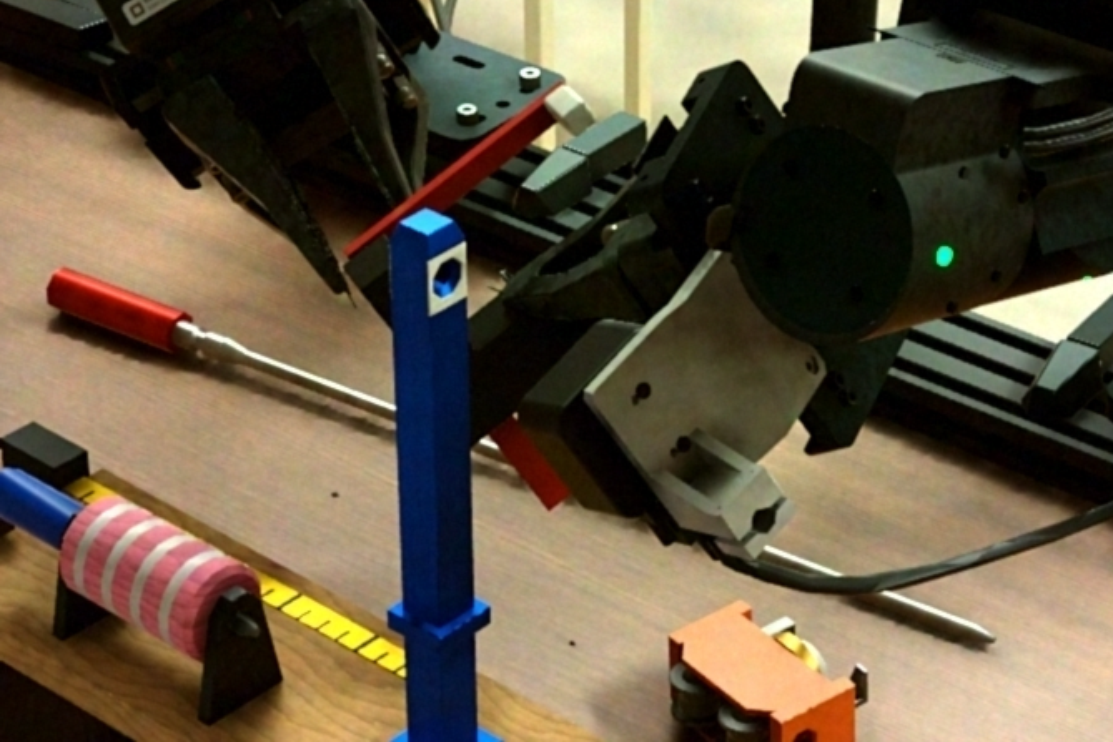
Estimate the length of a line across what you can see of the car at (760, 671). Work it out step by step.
Real span ~ 6.6 cm
Opposite edges: (668, 671), (868, 671)
Span in the image = 868 - 668 = 200 px
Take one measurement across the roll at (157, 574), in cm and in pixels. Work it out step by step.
Real span ~ 3.0 cm
Opposite edges: (129, 623), (182, 531)
Span in the image = sqrt((182 - 129)**2 + (623 - 531)**2) = 106 px
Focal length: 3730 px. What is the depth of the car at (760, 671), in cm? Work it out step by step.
Distance from the camera = focal length * real span / span in the image = 3730 * 6.6 / 200 = 123.1 cm
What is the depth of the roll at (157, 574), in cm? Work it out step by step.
Distance from the camera = focal length * real span / span in the image = 3730 * 3.0 / 106 = 105.6 cm
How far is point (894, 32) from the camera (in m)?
0.986
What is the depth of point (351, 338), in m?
1.451
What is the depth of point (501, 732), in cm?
105.0
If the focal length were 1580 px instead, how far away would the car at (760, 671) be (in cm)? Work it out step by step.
Distance from the camera = focal length * real span / span in the image = 1580 * 6.6 / 200 = 52.1 cm
